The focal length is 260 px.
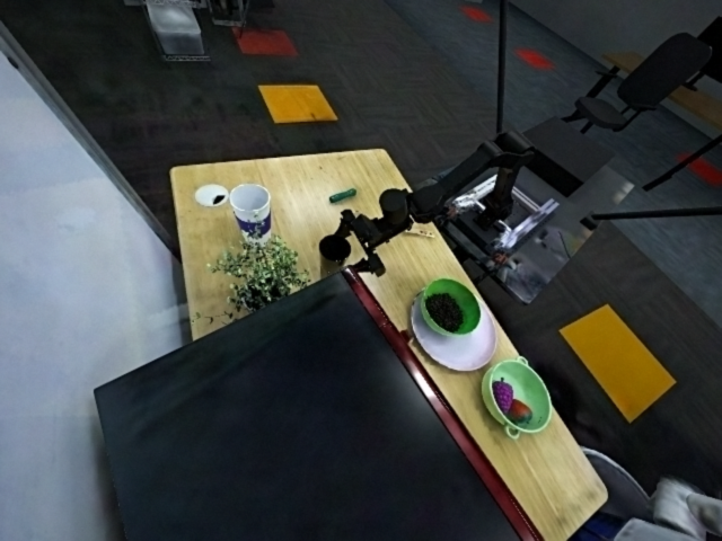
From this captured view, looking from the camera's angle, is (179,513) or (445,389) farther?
(445,389)

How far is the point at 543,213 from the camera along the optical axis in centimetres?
103.1

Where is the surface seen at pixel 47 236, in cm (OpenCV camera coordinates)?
(-39.9, -4.4, 33.7)

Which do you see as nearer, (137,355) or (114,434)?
(114,434)

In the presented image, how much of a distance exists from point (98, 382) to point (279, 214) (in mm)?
568

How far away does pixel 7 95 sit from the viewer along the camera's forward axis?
34.6cm

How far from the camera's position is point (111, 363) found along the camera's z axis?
377 mm

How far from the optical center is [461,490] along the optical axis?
29.6 cm

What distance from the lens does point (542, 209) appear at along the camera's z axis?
1.044 meters

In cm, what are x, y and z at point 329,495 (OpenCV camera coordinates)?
(-3.2, 23.4, 27.4)

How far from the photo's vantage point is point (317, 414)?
308 millimetres

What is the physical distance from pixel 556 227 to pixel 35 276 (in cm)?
143.0

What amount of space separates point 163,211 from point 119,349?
1.617 metres

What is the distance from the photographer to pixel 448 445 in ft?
1.035

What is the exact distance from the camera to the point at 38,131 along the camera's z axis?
15.13 inches

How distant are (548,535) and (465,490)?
18.03 inches

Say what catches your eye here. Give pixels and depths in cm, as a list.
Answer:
- mint-green container (533,389): 66.2 cm
- green plant (252,291): 58.2 cm
- green bowl (470,324): 69.5 cm

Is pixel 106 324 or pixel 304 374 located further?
pixel 106 324
